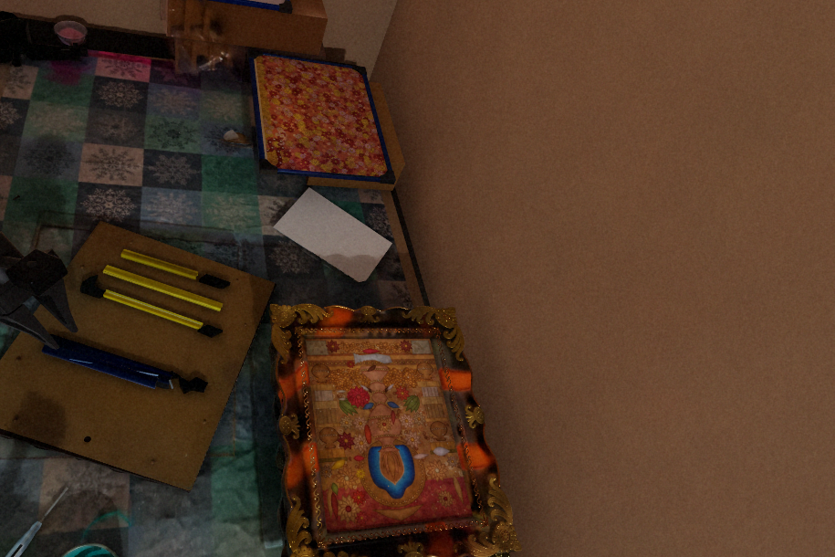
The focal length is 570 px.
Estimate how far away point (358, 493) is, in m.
0.698
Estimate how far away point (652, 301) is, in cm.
60.5
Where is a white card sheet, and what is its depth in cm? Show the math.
Position in the image: (317, 212)
Edges: (290, 207), (376, 264)
Size in pixels = √((376 − 290)² + (264 − 207)²) = 103 px
Actual size ≈ 19.0 cm
Distance = focal length × actual size ÷ size in pixels = 570 × 19.0 ÷ 103 = 105.1 cm
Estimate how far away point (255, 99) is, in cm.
106.3
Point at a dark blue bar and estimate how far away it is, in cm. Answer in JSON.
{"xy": [63, 342], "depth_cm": 76.3}
